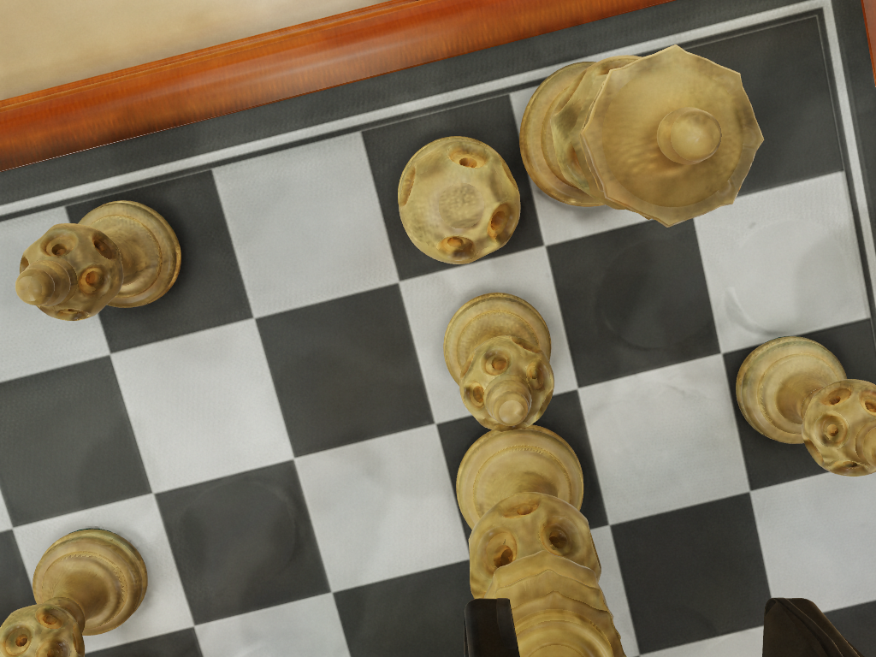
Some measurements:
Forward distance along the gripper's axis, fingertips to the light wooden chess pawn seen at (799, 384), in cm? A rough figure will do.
10 centimetres
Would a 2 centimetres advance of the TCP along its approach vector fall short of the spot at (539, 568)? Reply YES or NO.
YES
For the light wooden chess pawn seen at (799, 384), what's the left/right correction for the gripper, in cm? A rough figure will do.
6 centimetres right
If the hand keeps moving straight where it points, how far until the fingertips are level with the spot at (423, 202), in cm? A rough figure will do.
6 centimetres
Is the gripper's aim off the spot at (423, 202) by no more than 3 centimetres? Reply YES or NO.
NO
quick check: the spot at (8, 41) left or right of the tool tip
left
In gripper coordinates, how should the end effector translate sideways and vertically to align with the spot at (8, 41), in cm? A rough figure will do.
15 centimetres left and 11 centimetres up
